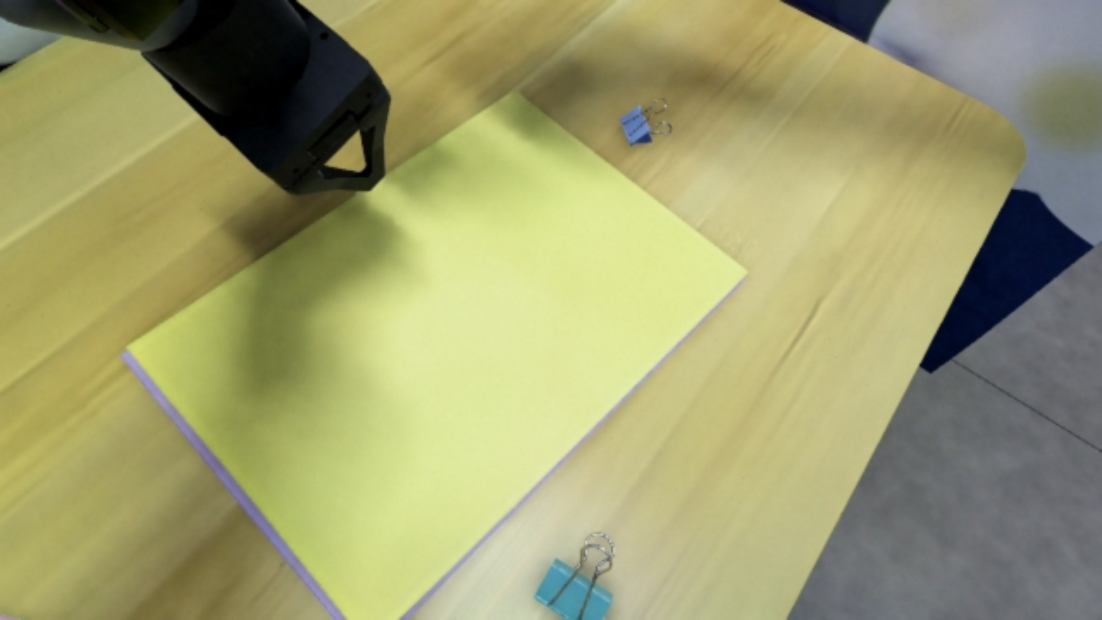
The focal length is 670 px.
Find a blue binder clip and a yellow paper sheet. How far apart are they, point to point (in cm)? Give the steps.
Blue binder clip: pixel (634, 123), depth ≈ 46.8 cm
Yellow paper sheet: pixel (493, 362), depth ≈ 37.6 cm
Gap in the image plane ≈ 18.4 cm
Depth gap = 46.8 − 37.6 = 9.2 cm
Distance = √(gap in the image plane² + depth gap²) = √(18.4² + 9.2²) = 20.6 cm
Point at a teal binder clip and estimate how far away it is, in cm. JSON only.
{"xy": [579, 593], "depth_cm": 31.2}
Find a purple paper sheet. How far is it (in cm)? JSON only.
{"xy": [305, 574], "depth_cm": 31.8}
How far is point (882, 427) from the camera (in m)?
0.378
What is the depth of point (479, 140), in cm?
45.6
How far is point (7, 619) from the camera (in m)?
0.298
